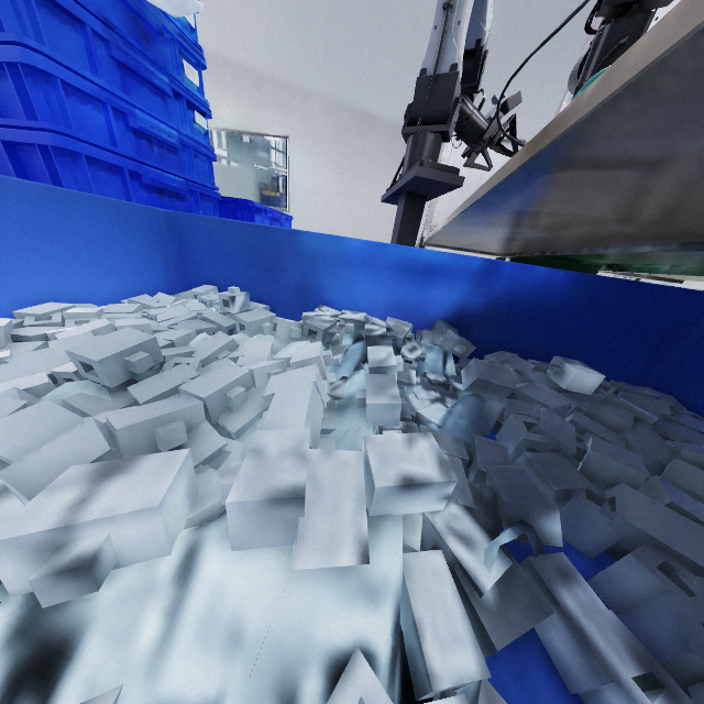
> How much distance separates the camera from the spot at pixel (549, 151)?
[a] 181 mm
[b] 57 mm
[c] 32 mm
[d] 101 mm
a
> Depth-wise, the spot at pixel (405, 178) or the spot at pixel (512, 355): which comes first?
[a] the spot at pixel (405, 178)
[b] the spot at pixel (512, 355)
b
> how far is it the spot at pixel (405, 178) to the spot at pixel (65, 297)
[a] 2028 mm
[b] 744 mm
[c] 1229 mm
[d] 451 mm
d
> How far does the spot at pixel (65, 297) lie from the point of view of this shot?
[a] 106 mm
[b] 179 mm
b
